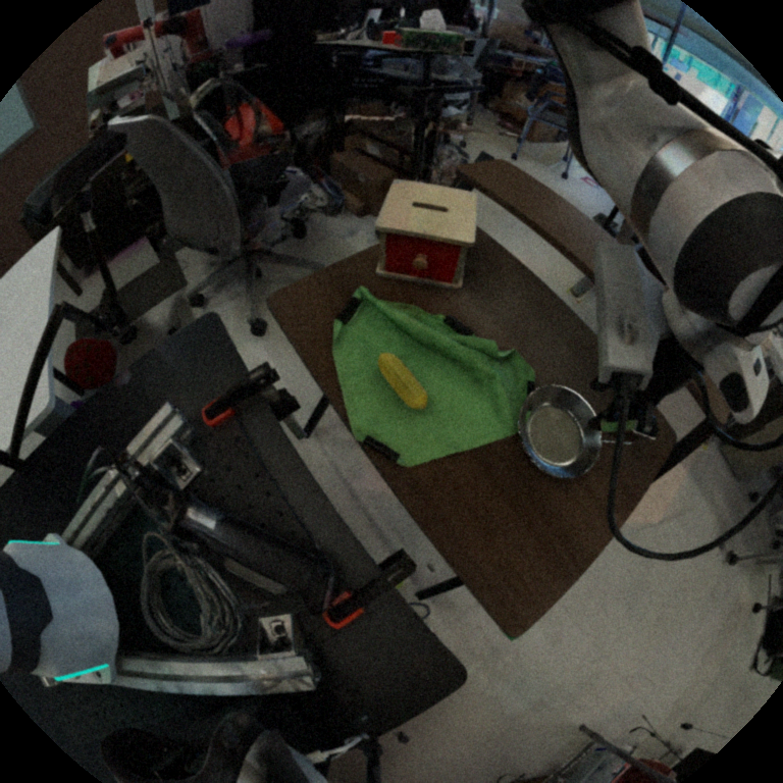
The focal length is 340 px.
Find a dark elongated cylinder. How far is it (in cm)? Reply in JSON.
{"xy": [230, 533], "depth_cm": 27.7}
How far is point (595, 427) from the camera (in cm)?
34.2
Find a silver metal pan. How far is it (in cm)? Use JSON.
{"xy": [559, 406], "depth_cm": 45.8}
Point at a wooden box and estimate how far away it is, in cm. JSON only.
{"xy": [423, 240], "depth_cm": 46.7}
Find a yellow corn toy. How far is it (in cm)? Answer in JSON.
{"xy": [393, 365], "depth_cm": 43.3}
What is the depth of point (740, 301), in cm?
9.0
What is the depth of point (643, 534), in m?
1.016
